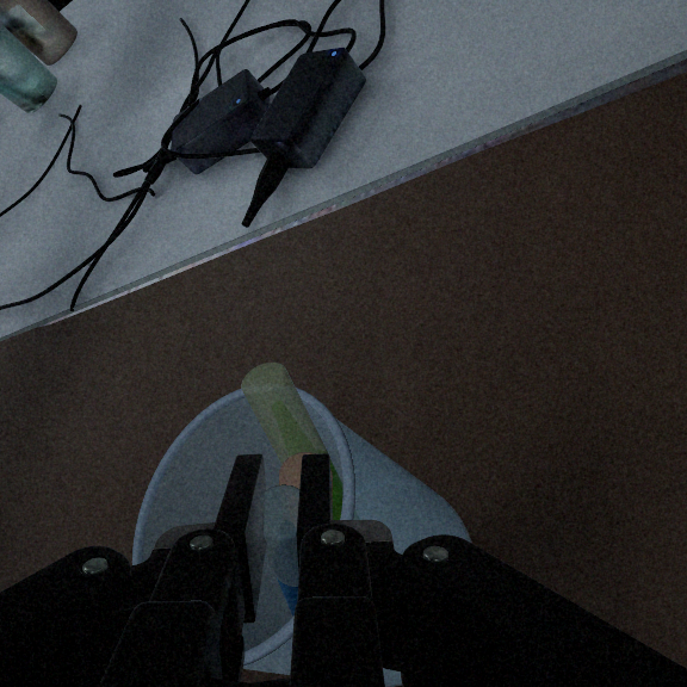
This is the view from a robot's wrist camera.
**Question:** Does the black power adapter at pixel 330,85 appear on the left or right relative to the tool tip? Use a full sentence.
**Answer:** The black power adapter at pixel 330,85 is positioned to the gripper's right.

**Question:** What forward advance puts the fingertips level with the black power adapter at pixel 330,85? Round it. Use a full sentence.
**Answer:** In the pointing direction, the distance still to close between the jaws and the black power adapter at pixel 330,85 is 32 cm.

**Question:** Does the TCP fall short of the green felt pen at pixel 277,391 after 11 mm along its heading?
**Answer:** Yes.

